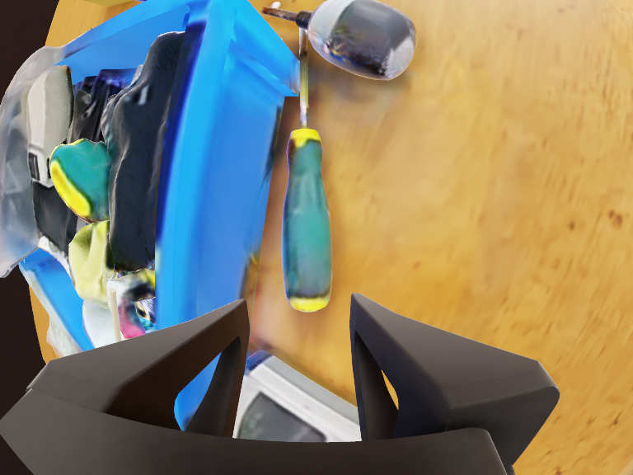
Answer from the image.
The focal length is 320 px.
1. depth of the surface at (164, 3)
93 millimetres
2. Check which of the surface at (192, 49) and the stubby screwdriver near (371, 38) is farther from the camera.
the stubby screwdriver near (371, 38)
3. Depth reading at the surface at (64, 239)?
201 millimetres
